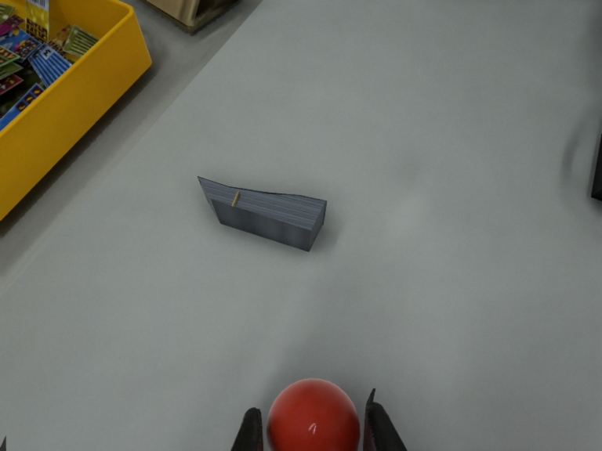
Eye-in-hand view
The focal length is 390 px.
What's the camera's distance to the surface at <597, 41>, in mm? 247 millimeters
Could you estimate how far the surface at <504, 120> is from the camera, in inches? 8.6 inches
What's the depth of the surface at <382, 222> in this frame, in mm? 191 millimeters
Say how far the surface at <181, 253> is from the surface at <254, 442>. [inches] 4.2 inches
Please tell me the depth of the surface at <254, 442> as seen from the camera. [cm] 9.3 centimeters
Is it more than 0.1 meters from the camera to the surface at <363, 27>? Yes
